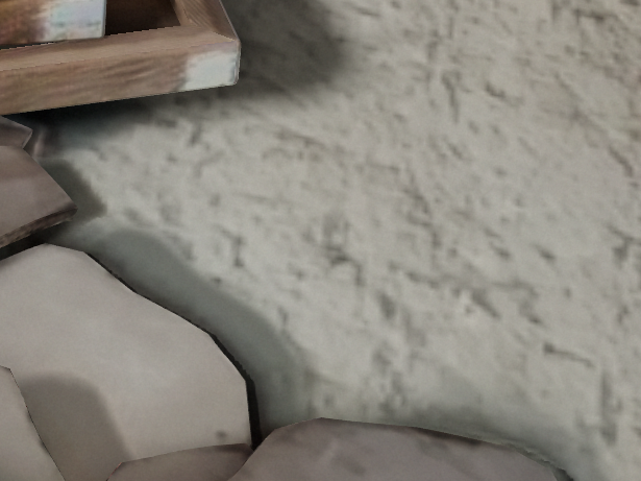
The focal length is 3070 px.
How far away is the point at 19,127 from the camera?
2.820ft

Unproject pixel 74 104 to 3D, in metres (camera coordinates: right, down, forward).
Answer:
(-0.067, -0.037, 0.840)

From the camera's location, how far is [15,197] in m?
0.828

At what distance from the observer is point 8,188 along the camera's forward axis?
0.829 metres

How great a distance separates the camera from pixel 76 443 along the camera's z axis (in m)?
0.791

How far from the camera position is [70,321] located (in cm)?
81.7

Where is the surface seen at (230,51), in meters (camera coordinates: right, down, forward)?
(-0.025, -0.052, 0.844)

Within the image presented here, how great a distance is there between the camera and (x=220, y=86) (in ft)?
2.795

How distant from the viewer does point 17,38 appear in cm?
83.2

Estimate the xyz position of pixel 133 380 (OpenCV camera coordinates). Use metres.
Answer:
(-0.049, 0.037, 0.807)

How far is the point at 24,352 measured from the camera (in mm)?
808

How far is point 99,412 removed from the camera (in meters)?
0.798
